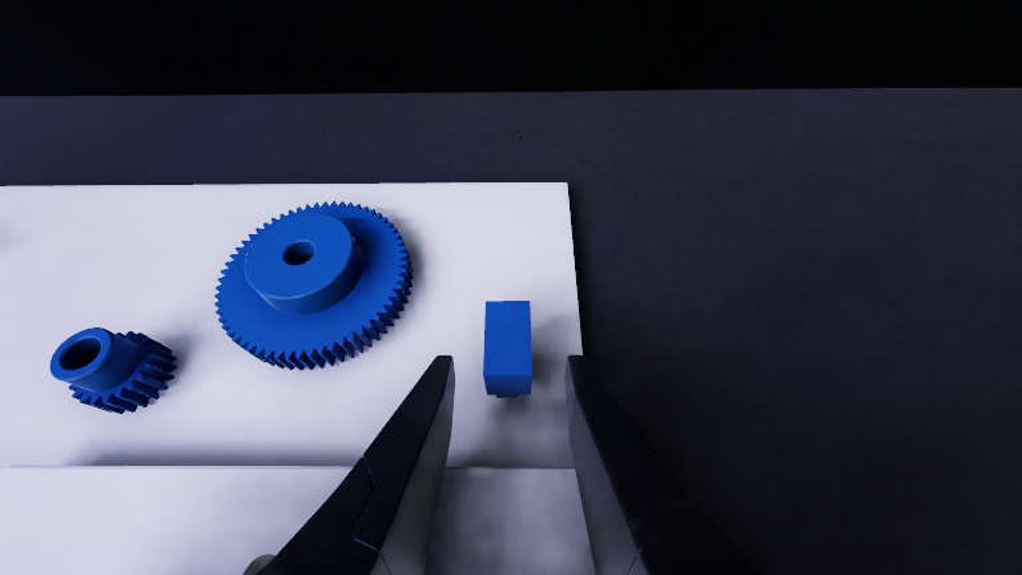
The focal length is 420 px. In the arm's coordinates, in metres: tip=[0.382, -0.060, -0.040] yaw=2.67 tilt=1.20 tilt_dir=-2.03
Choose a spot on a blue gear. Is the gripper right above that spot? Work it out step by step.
Blue gear: at (125, 358)
Where the gripper would land: (510, 387)
Gap right in the picture ≈ -0.109 m
Gap up in the picture ≈ 0.004 m
Picture right, in the arm's axes = (cos(yaw), sin(yaw)) = (cos(2.67), sin(2.67)) = (-0.891, 0.454)
Picture up, in the arm's axes = (-sin(yaw), cos(yaw)) = (-0.454, -0.891)
Move = gap right × picture right + gap up × picture up = -0.109 × (-0.891, 0.454) + 0.004 × (-0.454, -0.891) = (0.095, -0.053) m
New position = tip + move = (0.382, -0.060) + (0.095, -0.053) = (0.477, -0.113) m
Distance to move = √(0.095² + (-0.053)²) = 0.109 m
Lined up (within 0.02 m)? 0.109 ≥ 0.02, so no
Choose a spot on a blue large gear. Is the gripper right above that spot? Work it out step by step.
Blue large gear: at (314, 306)
Where the gripper would land: (510, 387)
Gap right in the picture ≈ -0.060 m
Gap up in the picture ≈ 0.021 m
Picture right, in the arm's axes = (cos(yaw), sin(yaw)) = (cos(2.67), sin(2.67)) = (-0.891, 0.454)
Picture up, in the arm's axes = (-sin(yaw), cos(yaw)) = (-0.454, -0.891)
Move = gap right × picture right + gap up × picture up = -0.060 × (-0.891, 0.454) + 0.021 × (-0.454, -0.891) = (0.044, -0.046) m
New position = tip + move = (0.382, -0.060) + (0.044, -0.046) = (0.426, -0.106) m
Distance to move = √(0.044² + (-0.046)²) = 0.064 m
Lined up (within 0.02 m)? 0.064 ≥ 0.02, so no
